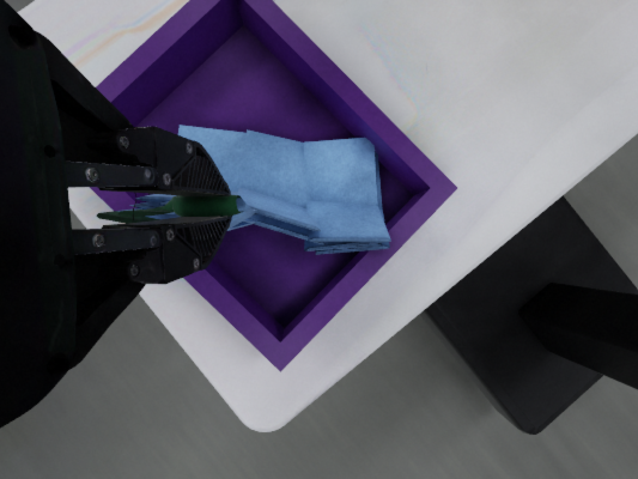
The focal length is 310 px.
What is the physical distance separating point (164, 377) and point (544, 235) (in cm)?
134.9

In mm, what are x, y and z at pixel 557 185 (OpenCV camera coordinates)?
(316, -72, 403)

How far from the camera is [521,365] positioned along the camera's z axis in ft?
3.030

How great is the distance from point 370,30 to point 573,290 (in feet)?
2.836

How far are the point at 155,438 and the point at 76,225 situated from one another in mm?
800

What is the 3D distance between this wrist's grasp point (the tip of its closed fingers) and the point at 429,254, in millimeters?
293

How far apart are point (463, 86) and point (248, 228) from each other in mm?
333

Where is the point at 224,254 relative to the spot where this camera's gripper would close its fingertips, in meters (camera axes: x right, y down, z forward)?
(-0.049, 0.039, 0.191)

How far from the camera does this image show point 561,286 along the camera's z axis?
0.877 metres

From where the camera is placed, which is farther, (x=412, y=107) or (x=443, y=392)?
(x=443, y=392)

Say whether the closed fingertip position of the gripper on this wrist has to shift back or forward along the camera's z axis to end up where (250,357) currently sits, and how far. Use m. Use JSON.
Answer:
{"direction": "forward", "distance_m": 0.194}

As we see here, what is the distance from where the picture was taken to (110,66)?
15.35 inches

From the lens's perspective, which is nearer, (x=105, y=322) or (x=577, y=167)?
(x=105, y=322)

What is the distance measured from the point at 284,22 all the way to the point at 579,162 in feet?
1.352

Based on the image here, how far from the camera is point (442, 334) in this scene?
0.955 metres

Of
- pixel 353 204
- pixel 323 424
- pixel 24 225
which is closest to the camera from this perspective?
pixel 24 225

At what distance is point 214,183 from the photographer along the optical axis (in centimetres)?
17.3

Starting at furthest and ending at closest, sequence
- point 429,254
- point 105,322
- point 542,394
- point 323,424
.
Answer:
point 323,424 → point 542,394 → point 429,254 → point 105,322

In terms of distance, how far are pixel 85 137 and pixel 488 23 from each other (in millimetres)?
494

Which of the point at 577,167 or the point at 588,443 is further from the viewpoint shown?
the point at 588,443

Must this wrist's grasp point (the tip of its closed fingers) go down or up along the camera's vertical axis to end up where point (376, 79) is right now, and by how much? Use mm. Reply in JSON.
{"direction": "up", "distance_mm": 185}

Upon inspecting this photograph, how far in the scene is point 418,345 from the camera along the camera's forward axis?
1.152 meters

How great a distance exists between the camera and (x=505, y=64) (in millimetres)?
404

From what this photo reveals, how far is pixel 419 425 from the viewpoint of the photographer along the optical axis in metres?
1.146

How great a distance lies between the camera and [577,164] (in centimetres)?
40.4

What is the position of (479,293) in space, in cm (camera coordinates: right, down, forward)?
(48.6, 16.5, 92.8)

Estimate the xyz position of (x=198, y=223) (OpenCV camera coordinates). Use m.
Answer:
(-0.059, -0.008, 0.153)
